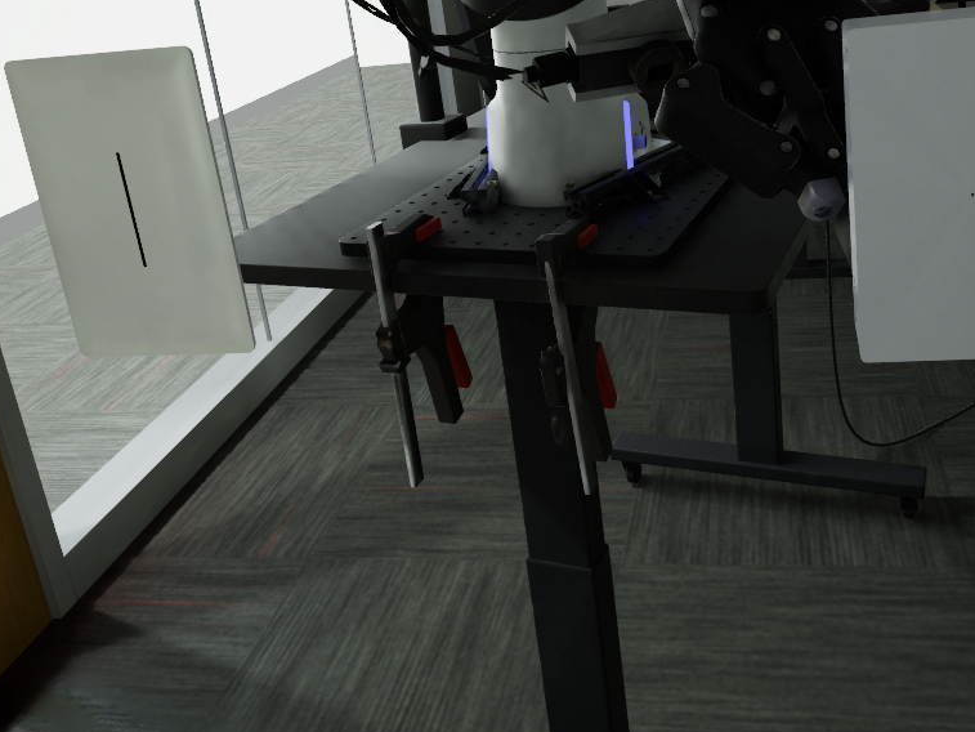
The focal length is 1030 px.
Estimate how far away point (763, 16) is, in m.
0.430
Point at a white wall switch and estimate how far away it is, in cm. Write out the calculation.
Location: (132, 146)
Opposite edges: (96, 52), (163, 355)
Size in pixels = √((163 - 96)² + (355 - 52)²) = 310 px
True size ≈ 12.0 cm
Depth = focal length × true size / size in pixels = 1030 × 12.0 / 310 = 39.9 cm
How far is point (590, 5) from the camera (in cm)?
91.6
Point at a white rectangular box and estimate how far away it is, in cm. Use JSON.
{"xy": [944, 138], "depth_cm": 32.9}
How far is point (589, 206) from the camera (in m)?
0.903
